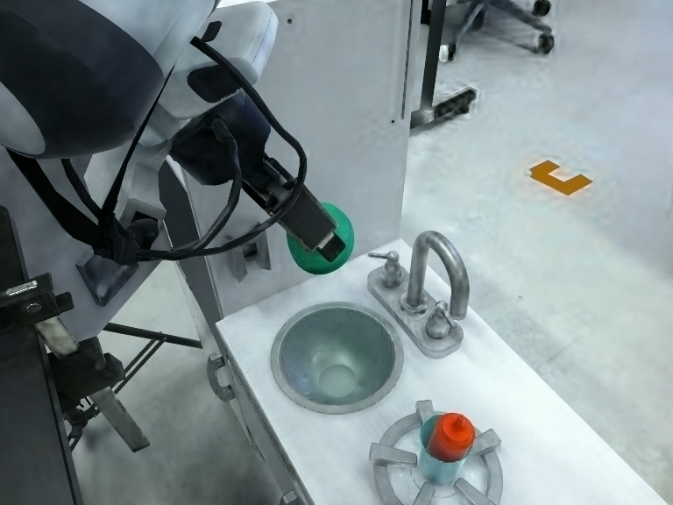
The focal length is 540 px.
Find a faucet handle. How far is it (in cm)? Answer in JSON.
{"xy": [439, 326], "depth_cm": 64.7}
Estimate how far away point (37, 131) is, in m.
0.212
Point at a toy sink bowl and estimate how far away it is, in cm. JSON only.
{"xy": [322, 347], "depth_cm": 73.2}
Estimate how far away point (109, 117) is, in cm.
21.8
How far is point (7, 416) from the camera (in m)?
0.338
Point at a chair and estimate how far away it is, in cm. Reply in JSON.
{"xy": [451, 49], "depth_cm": 213.3}
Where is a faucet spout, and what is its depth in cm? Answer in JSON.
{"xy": [431, 242], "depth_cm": 57.6}
